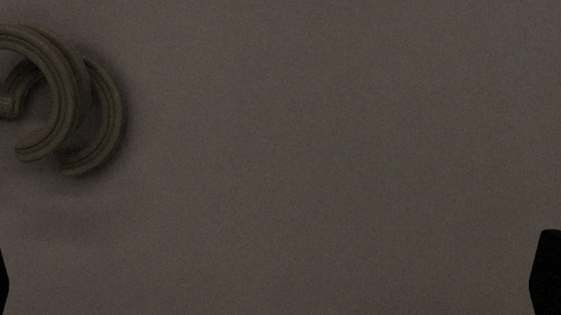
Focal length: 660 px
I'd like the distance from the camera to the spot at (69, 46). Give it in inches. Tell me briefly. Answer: Relative to the camera, the spot at (69, 46) sits at a depth of 12.3 in.
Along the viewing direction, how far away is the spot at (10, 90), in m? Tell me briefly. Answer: The distance between the lens and the spot at (10, 90) is 0.331 m.
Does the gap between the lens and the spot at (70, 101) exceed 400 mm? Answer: no
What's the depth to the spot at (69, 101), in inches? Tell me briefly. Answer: From the viewpoint of this photo, the spot at (69, 101) is 11.7 in away.
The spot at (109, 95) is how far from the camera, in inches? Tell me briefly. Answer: Relative to the camera, the spot at (109, 95) sits at a depth of 13.0 in.
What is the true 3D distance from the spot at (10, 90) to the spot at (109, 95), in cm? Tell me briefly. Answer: Going straight from the spot at (10, 90) to the spot at (109, 95) covers 5.0 cm.
